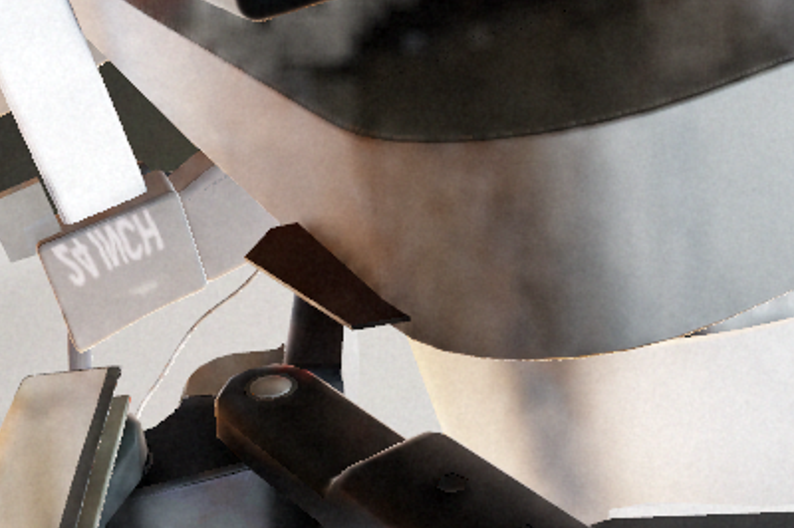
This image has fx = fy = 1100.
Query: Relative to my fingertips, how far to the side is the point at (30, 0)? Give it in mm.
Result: Left: 100mm.
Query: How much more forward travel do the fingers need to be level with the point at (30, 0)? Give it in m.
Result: 0.045m.
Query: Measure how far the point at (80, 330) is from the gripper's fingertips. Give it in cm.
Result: 10.9cm.
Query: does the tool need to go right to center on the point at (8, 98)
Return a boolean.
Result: False
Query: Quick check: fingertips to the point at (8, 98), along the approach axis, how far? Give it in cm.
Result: 4.1cm.
